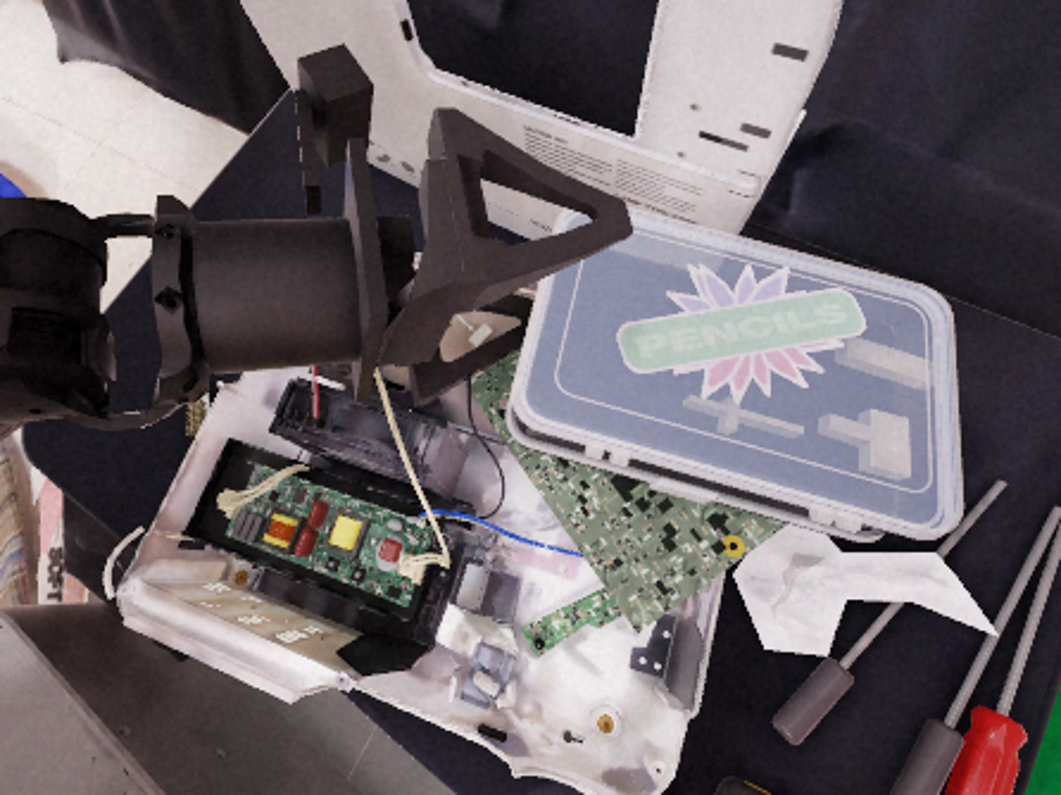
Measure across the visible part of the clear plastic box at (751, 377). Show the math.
Physical size ~ 17.0 cm
Edges: (528, 319), (960, 433)
Size in the image = sqrt((960 - 528)**2 + (433 - 319)**2) = 447 px
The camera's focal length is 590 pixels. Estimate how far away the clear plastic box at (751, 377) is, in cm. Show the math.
Distance = focal length * physical size / size in the image = 590 * 17.0 / 447 = 22.4 cm
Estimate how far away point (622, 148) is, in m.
0.282
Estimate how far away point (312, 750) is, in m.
0.521
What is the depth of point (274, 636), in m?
0.292
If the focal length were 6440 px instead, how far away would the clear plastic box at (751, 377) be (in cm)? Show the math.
Distance = focal length * physical size / size in the image = 6440 * 17.0 / 447 = 244.9 cm
